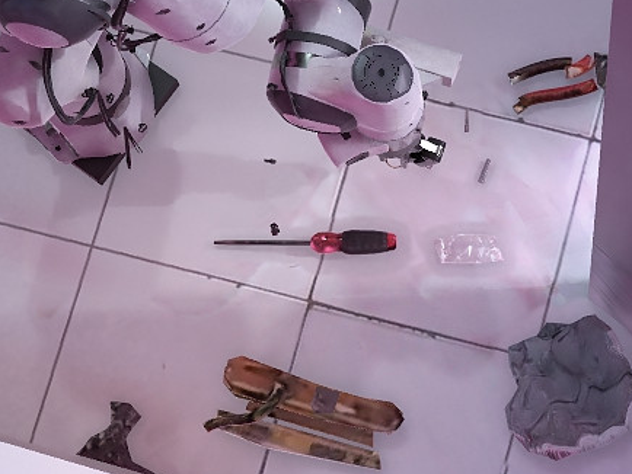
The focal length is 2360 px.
[INFO] distance the small clear plastic bag @ (x=472, y=246) to the long mottled brown bar @ (x=280, y=436): 0.35 metres.
[INFO] the spot at (x=571, y=339) z-depth: 2.97 metres.
[INFO] the spot at (x=315, y=386) camera range: 2.99 metres.
[INFO] camera depth of the grey rag @ (x=589, y=372): 2.96 metres.
[INFO] the grey rag @ (x=589, y=372) to the spot at (x=98, y=69) dist: 0.72 metres.
